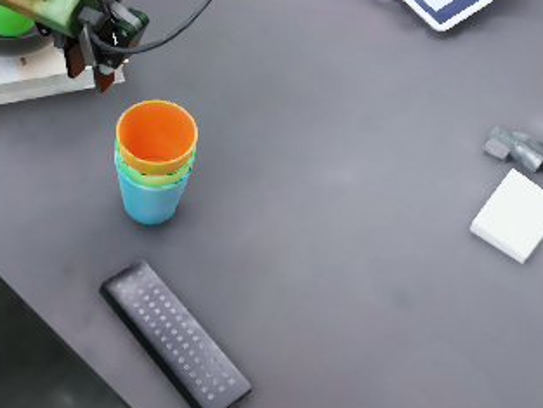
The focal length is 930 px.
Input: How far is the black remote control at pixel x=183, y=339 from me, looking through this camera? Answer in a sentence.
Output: From where the picture was taken, the black remote control at pixel x=183, y=339 is about 0.876 meters away.
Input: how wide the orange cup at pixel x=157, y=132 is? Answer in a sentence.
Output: The real-world width of the orange cup at pixel x=157, y=132 is close to 0.080 meters.
